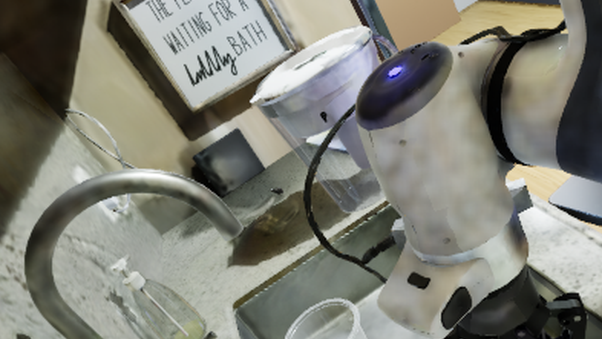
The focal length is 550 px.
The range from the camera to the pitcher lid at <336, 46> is 0.865 m.
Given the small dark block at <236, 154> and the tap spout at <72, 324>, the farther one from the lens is the small dark block.
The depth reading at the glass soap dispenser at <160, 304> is 0.846 m.
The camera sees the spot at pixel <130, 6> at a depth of 1.169 m.
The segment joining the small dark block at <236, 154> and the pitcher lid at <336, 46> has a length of 0.512 m.
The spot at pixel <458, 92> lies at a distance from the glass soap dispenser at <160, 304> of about 0.639 m.
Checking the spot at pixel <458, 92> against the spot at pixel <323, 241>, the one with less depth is the spot at pixel <458, 92>.
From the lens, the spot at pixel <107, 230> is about 1.035 m away.
